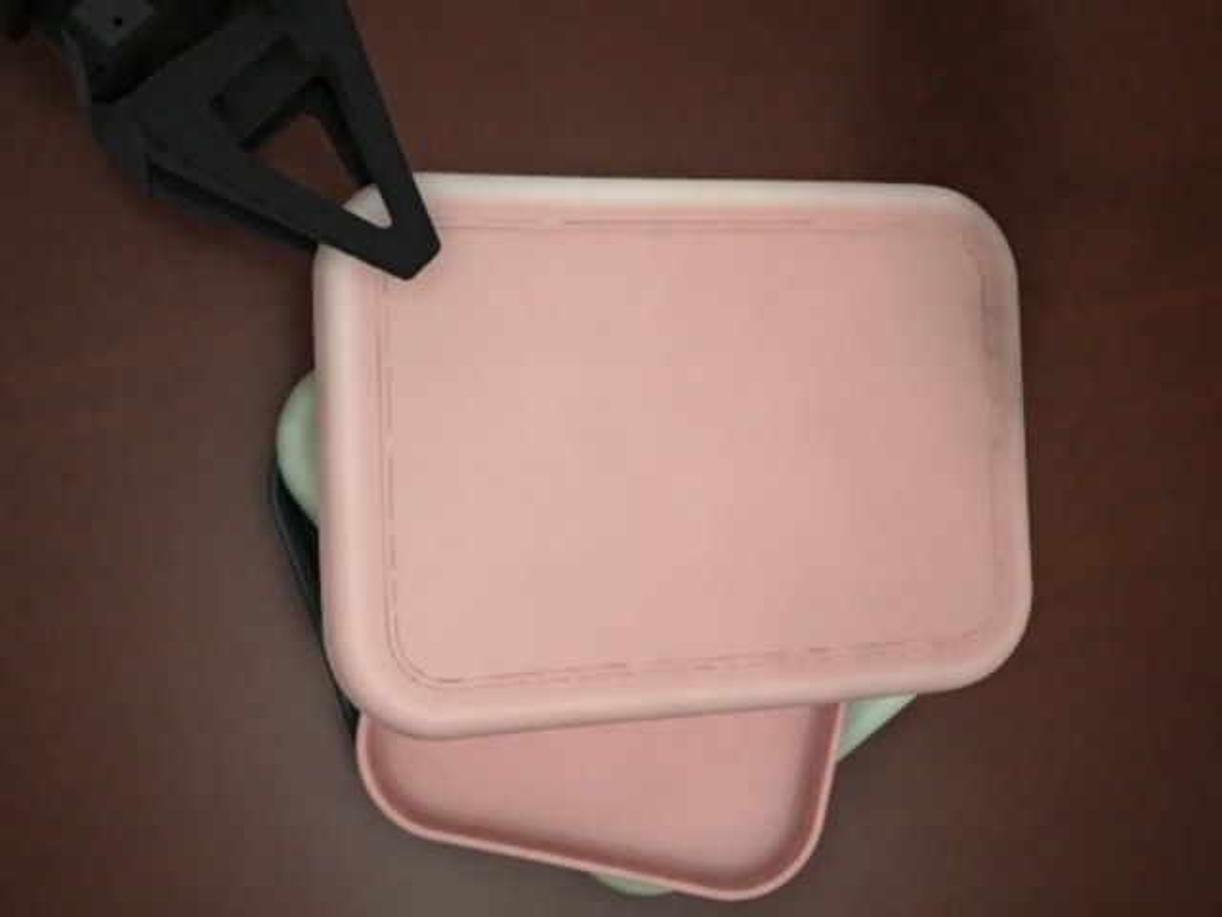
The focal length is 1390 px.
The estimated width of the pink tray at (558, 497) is 0.164m.
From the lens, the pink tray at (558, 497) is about 0.413m away.
